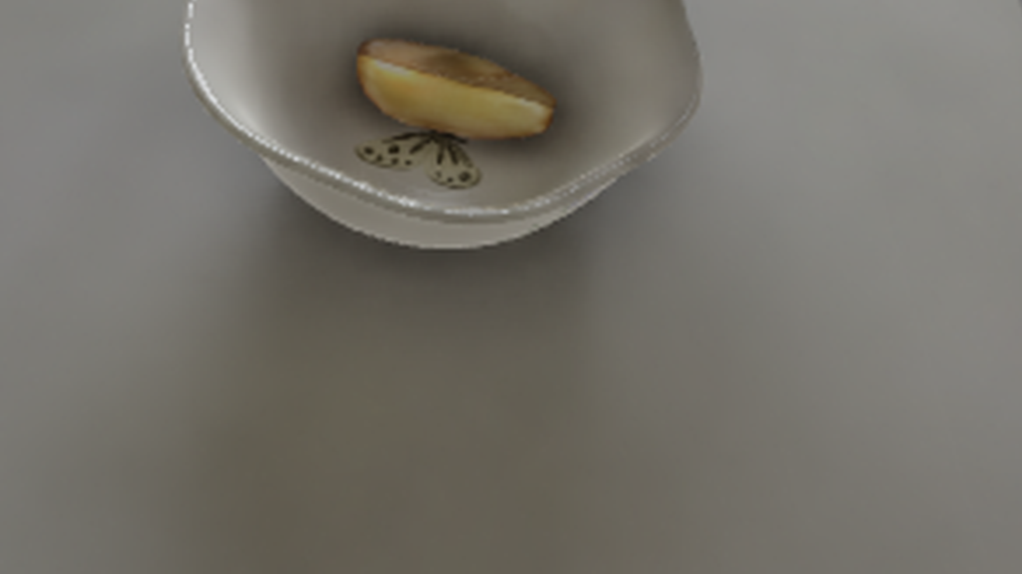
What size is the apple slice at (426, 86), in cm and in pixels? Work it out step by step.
True size ≈ 5.5 cm
Edge pixels: (357, 71), (552, 113)
Apparent size = sqrt((552 - 357)^2 + (113 - 71)^2) = 199 px
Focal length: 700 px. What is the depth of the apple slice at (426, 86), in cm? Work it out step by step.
Depth = focal length * true size / apparent size = 700 * 5.5 / 199 = 19.3 cm
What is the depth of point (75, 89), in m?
0.201
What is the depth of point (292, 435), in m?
0.166
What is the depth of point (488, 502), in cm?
16.7
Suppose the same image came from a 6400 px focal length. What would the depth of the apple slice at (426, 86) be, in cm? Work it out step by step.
Depth = focal length * true size / apparent size = 6400 * 5.5 / 199 = 176.9 cm
